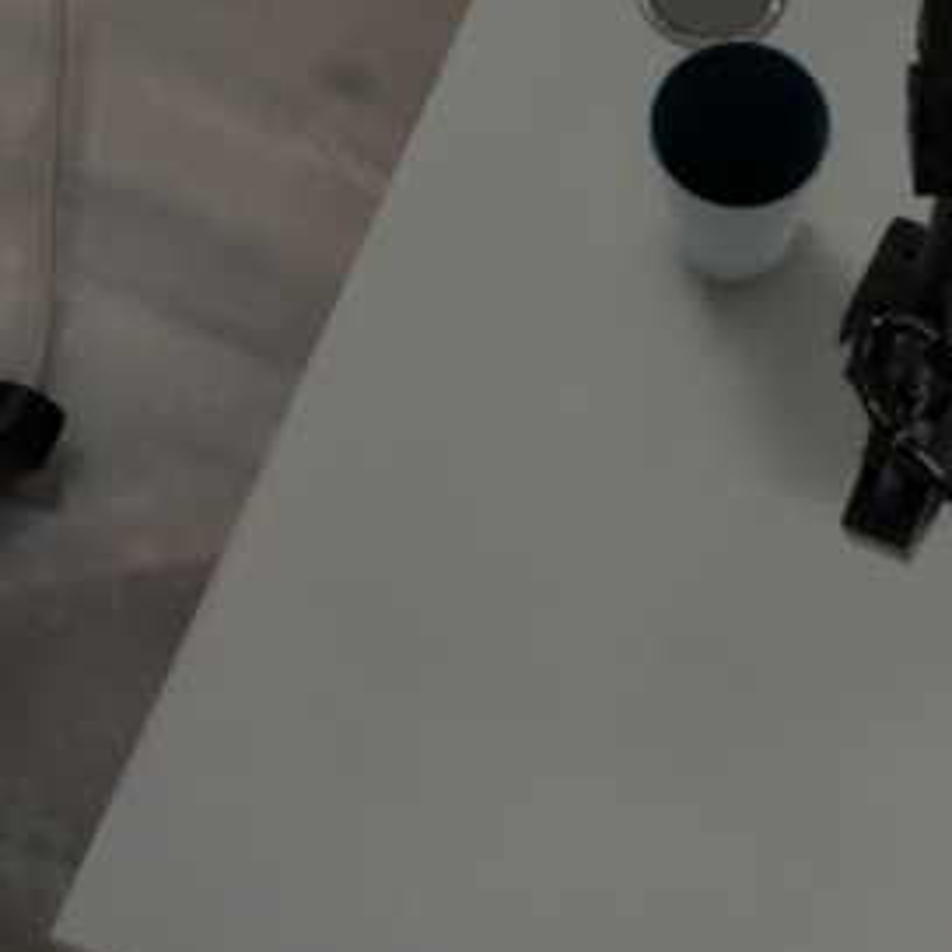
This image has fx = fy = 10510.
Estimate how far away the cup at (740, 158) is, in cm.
465.8
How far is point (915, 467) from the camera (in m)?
4.273
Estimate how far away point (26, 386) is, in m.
5.309
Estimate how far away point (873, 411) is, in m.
4.283
